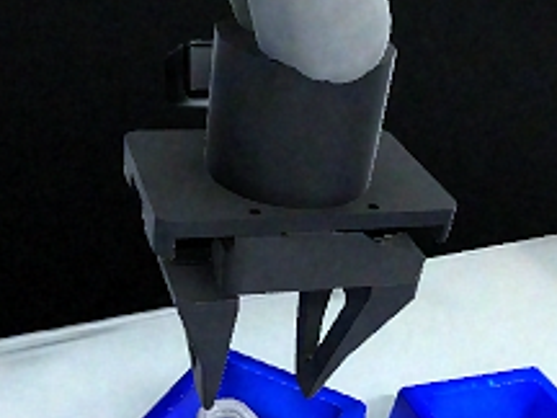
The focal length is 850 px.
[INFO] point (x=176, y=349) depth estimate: 430 mm
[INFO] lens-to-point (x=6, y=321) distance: 1594 mm
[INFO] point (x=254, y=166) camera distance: 265 mm
